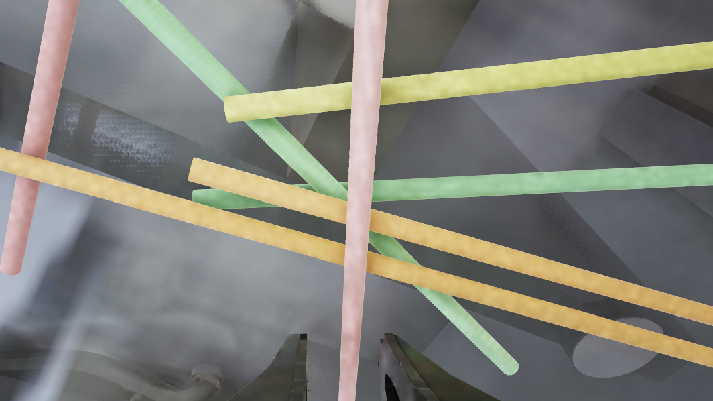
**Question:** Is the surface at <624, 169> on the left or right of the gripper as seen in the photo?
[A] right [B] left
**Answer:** A

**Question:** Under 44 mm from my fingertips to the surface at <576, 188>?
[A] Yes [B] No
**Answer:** B

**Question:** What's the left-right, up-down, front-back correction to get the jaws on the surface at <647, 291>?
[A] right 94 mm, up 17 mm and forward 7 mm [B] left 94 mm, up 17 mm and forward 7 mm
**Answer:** A

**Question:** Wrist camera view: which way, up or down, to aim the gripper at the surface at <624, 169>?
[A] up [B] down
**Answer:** A

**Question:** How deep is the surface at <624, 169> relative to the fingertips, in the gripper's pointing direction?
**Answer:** 8 mm

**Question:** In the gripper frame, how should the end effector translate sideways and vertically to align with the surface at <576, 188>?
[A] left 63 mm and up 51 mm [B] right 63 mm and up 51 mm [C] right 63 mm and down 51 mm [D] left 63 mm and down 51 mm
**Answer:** B

